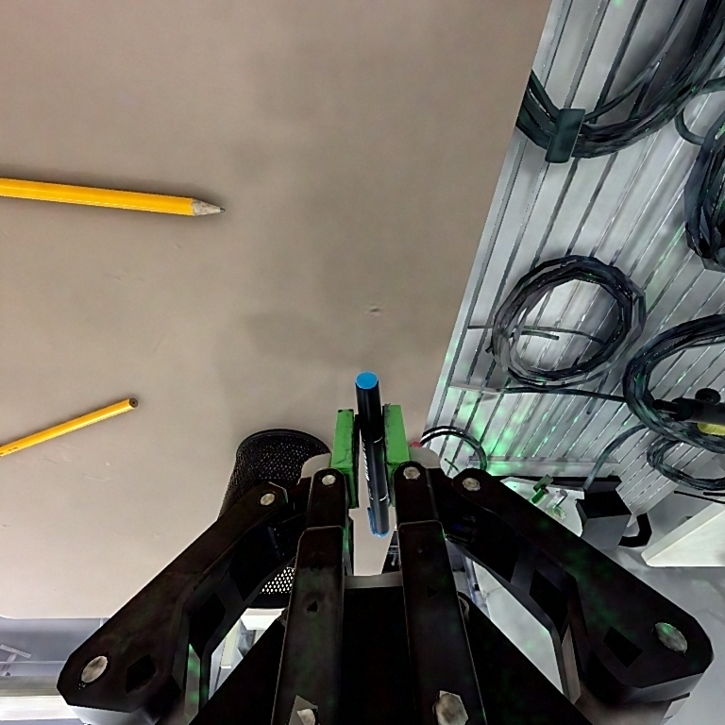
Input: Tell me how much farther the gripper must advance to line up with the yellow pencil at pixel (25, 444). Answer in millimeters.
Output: 78 mm in the pointing direction.
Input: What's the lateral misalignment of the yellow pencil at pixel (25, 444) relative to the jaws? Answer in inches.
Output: Around 10.4 in left.
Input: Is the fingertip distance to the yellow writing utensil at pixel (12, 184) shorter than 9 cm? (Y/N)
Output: N
